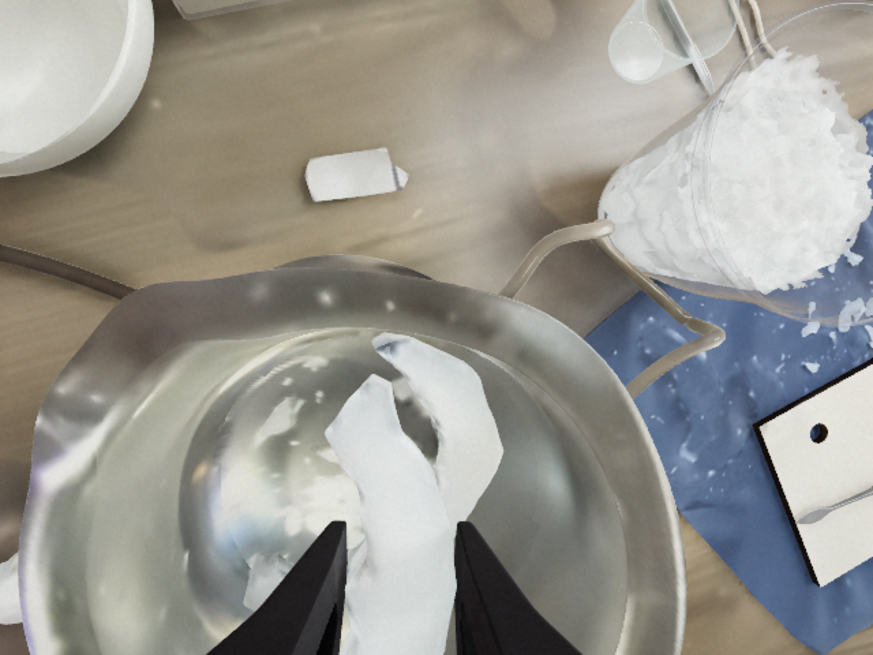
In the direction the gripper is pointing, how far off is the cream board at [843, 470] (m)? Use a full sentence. For the fingertips to be even with the cream board at [843, 470], the arm must advance 0.135 meters.
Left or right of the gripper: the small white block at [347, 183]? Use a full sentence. The lateral correction needed for the small white block at [347, 183] is to the left.
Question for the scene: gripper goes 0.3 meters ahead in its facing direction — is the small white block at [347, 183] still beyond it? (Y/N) N
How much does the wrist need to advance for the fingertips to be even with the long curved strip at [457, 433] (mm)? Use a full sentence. Along the gripper's pointing direction, the long curved strip at [457, 433] lies ahead of the fingertips by 35 millimeters.
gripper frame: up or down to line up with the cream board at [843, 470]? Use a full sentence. In the gripper's frame, pointing straight at the cream board at [843, 470] requires the gripper to move down.
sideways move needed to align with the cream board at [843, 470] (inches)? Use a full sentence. Relative to the jaws, the side-to-side position of the cream board at [843, 470] is 9.0 inches to the right.
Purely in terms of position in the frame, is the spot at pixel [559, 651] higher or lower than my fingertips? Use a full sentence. The spot at pixel [559, 651] is lower in the frame.
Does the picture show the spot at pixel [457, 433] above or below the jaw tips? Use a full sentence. The spot at pixel [457, 433] appears above the jaw tips in the picture.
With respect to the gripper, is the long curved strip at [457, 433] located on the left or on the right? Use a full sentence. Measured against the claw, the long curved strip at [457, 433] lies right.
